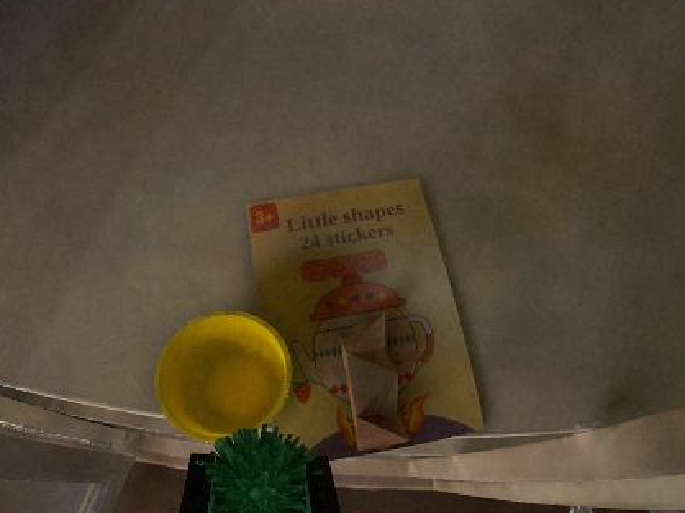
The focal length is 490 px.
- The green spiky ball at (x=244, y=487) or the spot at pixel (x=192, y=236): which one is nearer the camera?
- the green spiky ball at (x=244, y=487)
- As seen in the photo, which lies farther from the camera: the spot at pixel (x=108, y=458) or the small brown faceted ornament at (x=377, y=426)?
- the spot at pixel (x=108, y=458)
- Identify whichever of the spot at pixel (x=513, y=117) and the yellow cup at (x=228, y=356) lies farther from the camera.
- the spot at pixel (x=513, y=117)
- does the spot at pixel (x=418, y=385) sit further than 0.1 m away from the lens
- yes
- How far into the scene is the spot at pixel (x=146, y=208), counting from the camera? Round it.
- 0.28 m
